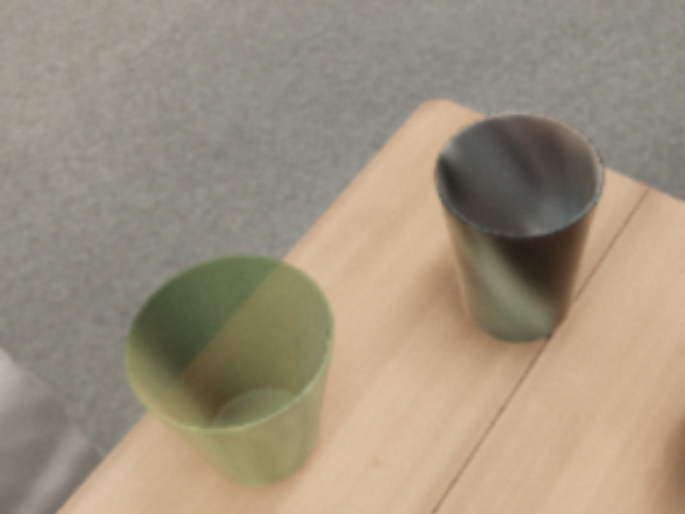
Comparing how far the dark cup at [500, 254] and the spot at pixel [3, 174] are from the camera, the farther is the spot at pixel [3, 174].
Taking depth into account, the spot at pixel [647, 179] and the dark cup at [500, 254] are 0.76 metres apart.
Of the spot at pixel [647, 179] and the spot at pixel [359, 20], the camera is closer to the spot at pixel [647, 179].
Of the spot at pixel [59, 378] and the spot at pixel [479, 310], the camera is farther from the spot at pixel [59, 378].
